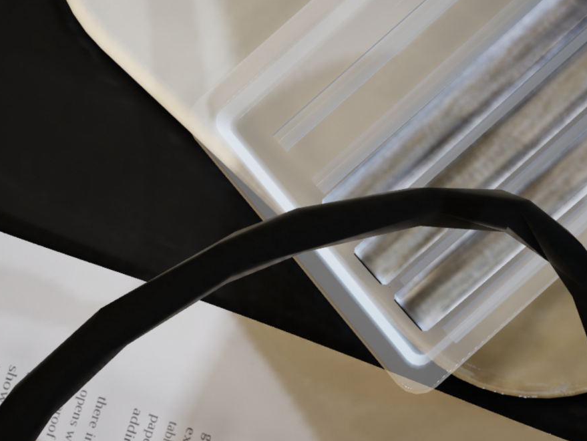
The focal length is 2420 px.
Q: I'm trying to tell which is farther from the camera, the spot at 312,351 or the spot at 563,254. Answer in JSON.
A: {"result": "spot at 312,351"}
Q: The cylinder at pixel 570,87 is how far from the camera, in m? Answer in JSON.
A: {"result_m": 0.514}
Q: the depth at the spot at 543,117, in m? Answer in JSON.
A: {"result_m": 0.514}
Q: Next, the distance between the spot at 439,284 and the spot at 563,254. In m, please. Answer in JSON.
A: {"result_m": 0.189}
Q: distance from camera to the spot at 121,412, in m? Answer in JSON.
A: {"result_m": 0.543}
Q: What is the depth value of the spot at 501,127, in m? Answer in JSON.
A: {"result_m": 0.516}
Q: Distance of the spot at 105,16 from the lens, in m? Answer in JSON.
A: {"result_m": 0.543}
